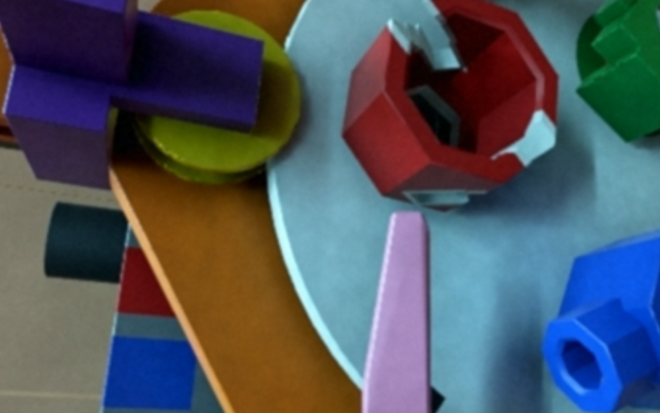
- Is it the spot at <604, 52> or the purple branching block @ <218, 107> that's closer to the camera?
- The purple branching block @ <218, 107>.
- What's the z-distance of the spot at <646, 322> from the camera? Report lengths in cm.
- Approximately 11.7 cm.
- What distance is the spot at <514, 292> from the camera at? Report lengths in cm.
- Approximately 13.9 cm.
- Please determine how far apart the spot at <108, 321> and the purple branching block @ <218, 107> are. Report lengths in cm.
- Approximately 36.2 cm.
- Find out if the spot at <328, 314> is farther than 6.6 cm from the camera
Return a boolean.
- True
- Taking the spot at <535, 303> as the closer one, how much farther is the spot at <108, 321>? Report lengths in cm.
- Approximately 29.9 cm.
